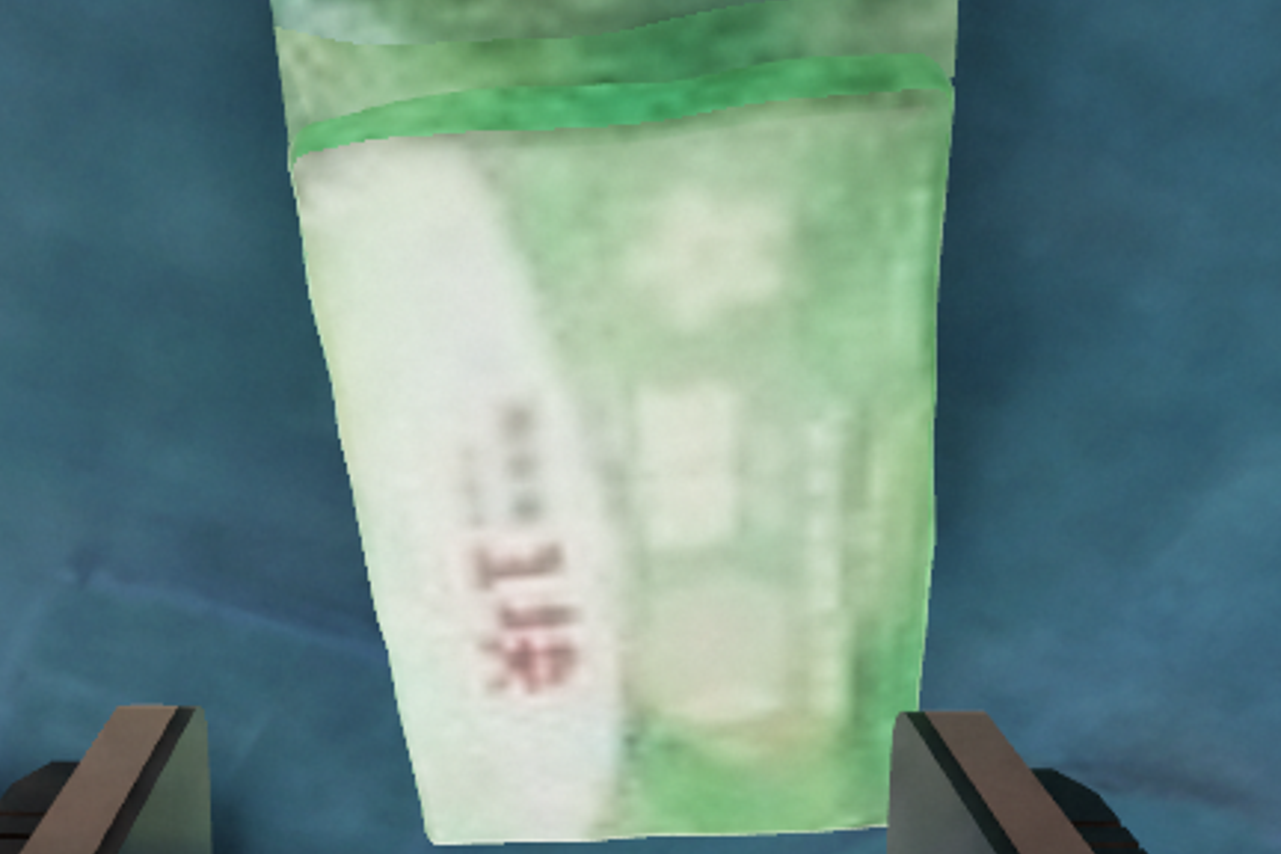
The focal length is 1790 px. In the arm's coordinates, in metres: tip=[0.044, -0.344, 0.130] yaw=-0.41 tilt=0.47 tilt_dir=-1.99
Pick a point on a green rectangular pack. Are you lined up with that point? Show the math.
Green rectangular pack: at (641, 295)
Going straight down, the gripper lands at: (545, 399)
Gap right in the picture ≈ 0.010 m
Gap up in the picture ≈ 0.014 m
Picture right, in the arm's axes = (cos(yaw), sin(yaw)) = (cos(-0.41), sin(-0.41)) = (0.917, -0.399)
Picture up, in the arm's axes = (-sin(yaw), cos(yaw)) = (0.399, 0.917)
Move = gap right × picture right + gap up × picture up = 0.010 × (0.917, -0.399) + 0.014 × (0.399, 0.917) = (0.015, 0.009) m
New position = tip + move = (0.044, -0.344) + (0.015, 0.009) = (0.059, -0.335) m
Distance to move = √(0.015² + 0.009²) = 0.017 m
Lined up (within 0.02 m)? 0.017 < 0.02, so yes
